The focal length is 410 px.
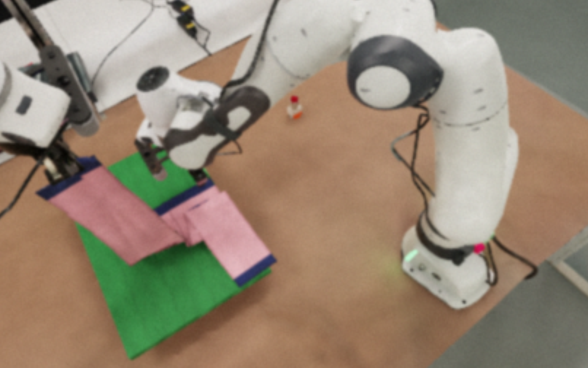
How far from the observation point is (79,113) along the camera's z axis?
0.454 m

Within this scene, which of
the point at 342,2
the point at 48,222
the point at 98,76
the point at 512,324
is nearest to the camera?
the point at 342,2

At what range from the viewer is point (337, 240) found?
3.521ft

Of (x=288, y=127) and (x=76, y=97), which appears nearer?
(x=76, y=97)

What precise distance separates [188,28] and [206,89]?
0.872m

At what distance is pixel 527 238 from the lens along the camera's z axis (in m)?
1.058

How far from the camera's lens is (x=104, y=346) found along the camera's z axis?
3.118 ft

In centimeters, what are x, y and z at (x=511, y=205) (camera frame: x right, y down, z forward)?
(57.7, 5.6, 111.0)

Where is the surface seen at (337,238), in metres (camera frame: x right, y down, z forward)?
(0.114, 0.144, 1.075)

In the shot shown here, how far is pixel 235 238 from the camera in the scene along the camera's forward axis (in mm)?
991

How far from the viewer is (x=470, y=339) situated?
161.4 cm

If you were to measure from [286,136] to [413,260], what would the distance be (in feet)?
1.722

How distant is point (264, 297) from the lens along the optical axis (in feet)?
3.282

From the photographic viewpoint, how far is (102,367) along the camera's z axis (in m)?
0.927

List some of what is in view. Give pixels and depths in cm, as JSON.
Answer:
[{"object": "jogging trousers", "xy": [240, 244], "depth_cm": 98.5}]

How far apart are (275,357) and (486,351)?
1050mm

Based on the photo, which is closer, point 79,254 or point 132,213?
point 132,213

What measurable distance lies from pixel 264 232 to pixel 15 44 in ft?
4.298
